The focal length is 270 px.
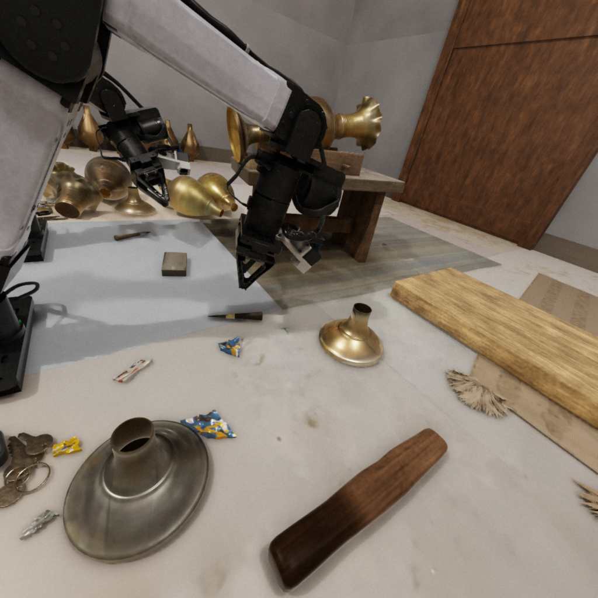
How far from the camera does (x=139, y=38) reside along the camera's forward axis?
10.09 inches

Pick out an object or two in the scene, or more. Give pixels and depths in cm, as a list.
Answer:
- brown wooden bench [365,193]: 84.2 cm
- brown wooden bar [288,553]: 22.8 cm

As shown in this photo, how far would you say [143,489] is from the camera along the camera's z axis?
0.25 meters

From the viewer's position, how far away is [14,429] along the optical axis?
11.97 inches

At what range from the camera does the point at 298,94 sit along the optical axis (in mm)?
327

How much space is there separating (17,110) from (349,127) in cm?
67.8

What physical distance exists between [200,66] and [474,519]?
0.58 m

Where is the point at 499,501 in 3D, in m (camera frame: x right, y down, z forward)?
(0.241, 0.245, 0.329)

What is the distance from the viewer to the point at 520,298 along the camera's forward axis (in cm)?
87.6

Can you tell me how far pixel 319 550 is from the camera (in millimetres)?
235

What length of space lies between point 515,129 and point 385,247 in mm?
1154

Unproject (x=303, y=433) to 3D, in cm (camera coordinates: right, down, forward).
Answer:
(0.7, 17.7, 36.1)

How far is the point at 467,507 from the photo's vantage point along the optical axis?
1.042ft

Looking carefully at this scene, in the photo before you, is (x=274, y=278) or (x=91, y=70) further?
(x=274, y=278)

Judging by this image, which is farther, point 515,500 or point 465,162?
point 465,162

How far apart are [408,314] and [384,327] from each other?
0.11 m

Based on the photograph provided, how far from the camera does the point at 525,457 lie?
38.8 cm

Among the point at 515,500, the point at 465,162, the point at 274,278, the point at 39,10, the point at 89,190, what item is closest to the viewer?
the point at 39,10
